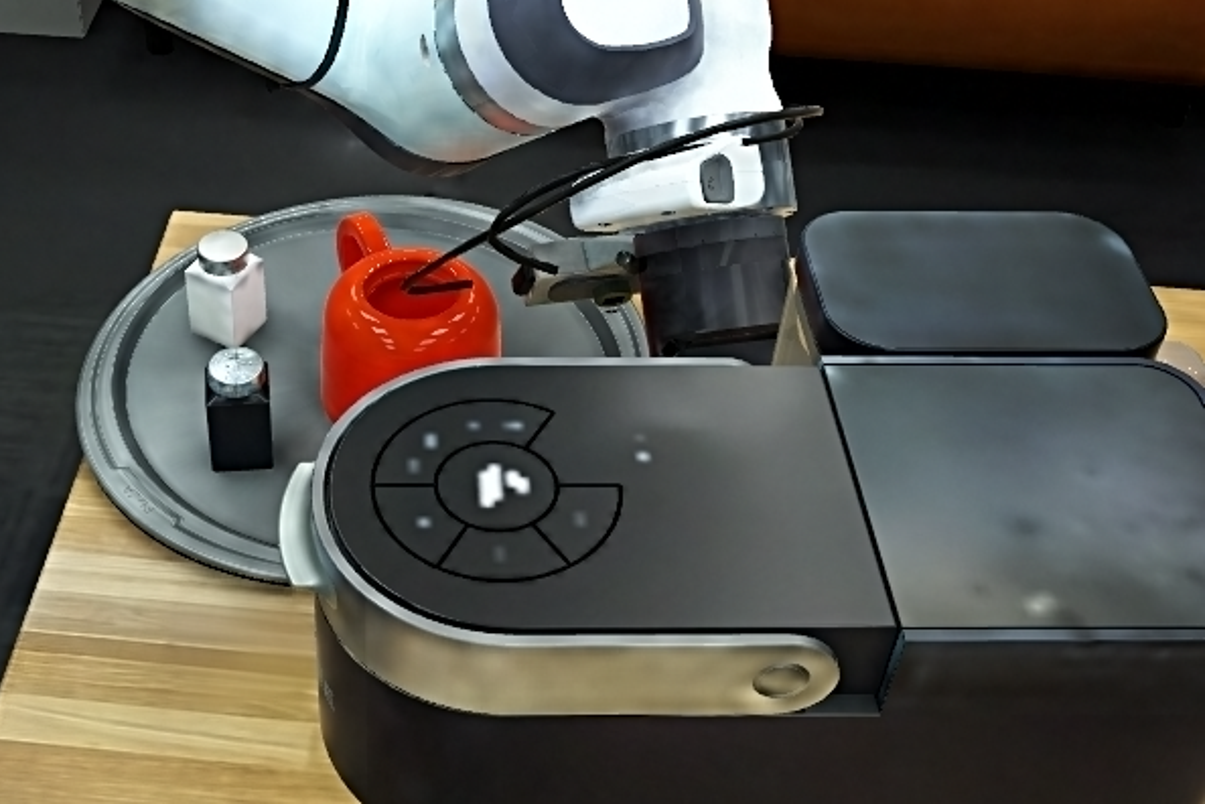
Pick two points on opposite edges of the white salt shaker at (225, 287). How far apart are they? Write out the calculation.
Physical size ~ 4.6 cm
Endpoints: (187, 291), (263, 285)
Apparent size = sqrt((263 - 187)**2 + (291 - 285)**2) = 76 px
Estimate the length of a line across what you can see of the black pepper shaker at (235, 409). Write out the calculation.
Physical size ~ 3.4 cm
Endpoints: (207, 411), (269, 407)
Apparent size = sqrt((269 - 207)**2 + (411 - 407)**2) = 62 px
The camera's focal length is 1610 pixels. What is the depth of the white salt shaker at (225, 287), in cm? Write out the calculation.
Distance = focal length * physical size / apparent size = 1610 * 4.6 / 76 = 97.4 cm
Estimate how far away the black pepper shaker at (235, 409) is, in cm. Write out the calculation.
Distance = focal length * physical size / apparent size = 1610 * 3.4 / 62 = 88.3 cm
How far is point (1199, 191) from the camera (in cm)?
240.6
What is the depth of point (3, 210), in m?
2.32
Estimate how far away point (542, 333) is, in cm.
100.9
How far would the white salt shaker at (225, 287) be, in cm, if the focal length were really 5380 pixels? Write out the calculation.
Distance = focal length * physical size / apparent size = 5380 * 4.6 / 76 = 325.6 cm
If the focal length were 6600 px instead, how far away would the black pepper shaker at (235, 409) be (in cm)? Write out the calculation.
Distance = focal length * physical size / apparent size = 6600 * 3.4 / 62 = 361.9 cm
